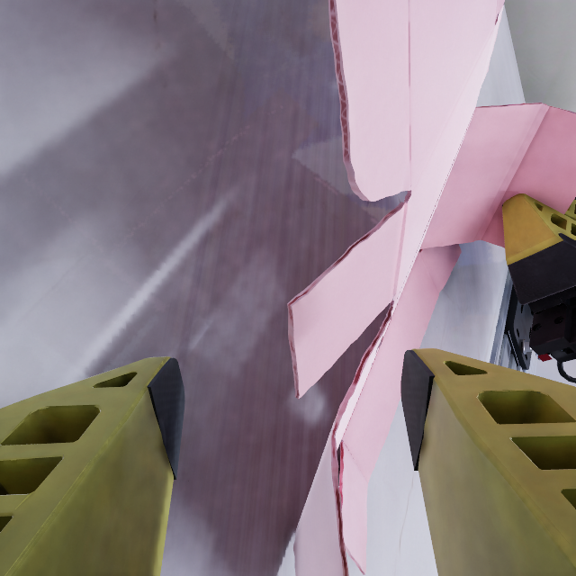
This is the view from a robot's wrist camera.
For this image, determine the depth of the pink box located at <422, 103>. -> 0.121 m
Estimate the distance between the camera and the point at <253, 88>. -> 0.197 m
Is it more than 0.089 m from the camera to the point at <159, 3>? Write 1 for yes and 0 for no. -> 1
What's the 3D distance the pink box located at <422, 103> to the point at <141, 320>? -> 0.100 m
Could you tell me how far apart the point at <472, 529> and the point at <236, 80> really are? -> 0.174 m
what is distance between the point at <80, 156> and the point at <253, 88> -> 0.088 m
